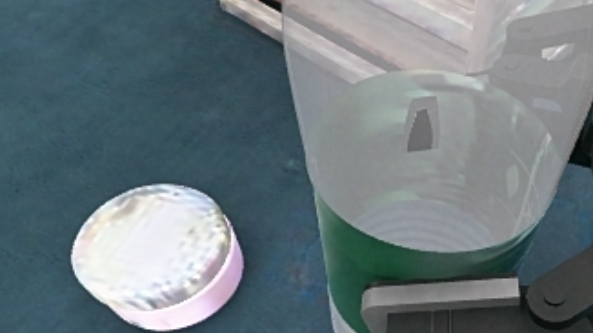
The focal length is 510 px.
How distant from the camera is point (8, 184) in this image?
0.317 meters

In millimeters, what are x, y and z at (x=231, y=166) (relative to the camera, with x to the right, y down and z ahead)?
(-29, 3, 305)

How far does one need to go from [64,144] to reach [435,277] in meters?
0.268

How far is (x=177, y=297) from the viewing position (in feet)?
0.726

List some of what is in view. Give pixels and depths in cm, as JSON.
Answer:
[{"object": "round container", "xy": [195, 312], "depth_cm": 23.4}]

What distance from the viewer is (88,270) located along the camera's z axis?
0.230 meters

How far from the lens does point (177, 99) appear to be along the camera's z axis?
0.349m

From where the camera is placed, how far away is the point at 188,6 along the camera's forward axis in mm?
417

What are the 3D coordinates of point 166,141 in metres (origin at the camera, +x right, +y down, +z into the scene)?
(-0.065, -0.010, 0.325)

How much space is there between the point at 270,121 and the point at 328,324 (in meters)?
0.139

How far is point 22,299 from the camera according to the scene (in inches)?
10.46

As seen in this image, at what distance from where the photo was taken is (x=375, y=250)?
0.115 meters

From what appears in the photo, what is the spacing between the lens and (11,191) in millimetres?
313
